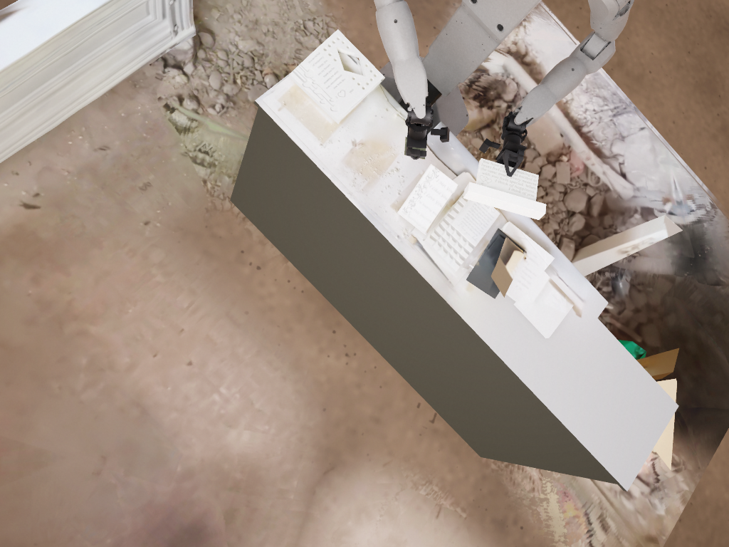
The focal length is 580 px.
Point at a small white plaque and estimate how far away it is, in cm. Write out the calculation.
Pixel: (433, 189)
Endpoints: (411, 224), (445, 174)
Size in pixels = √((445 − 411)² + (224 − 174)²) = 60 px
True size ≈ 19.5 cm
Distance from the camera = focal length × true size ÷ size in pixels = 580 × 19.5 ÷ 60 = 188.5 cm
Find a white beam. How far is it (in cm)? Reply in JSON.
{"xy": [583, 263], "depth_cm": 314.7}
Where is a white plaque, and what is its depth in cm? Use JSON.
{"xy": [517, 201], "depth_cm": 182.2}
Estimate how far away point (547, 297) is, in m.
2.01
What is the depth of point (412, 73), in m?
1.69
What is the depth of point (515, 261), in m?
1.96
